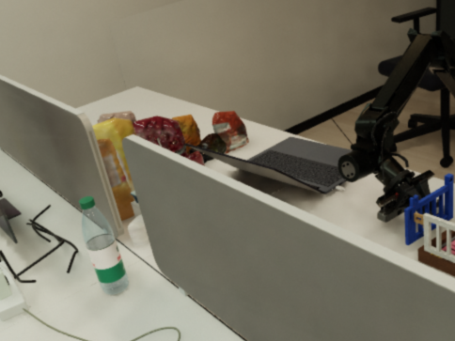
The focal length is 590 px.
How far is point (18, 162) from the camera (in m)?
2.17
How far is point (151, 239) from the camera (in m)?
1.27
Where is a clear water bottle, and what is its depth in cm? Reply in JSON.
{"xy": [97, 247], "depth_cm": 124.5}
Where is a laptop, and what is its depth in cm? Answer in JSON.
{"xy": [323, 176], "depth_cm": 159.6}
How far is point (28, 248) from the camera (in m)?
1.57
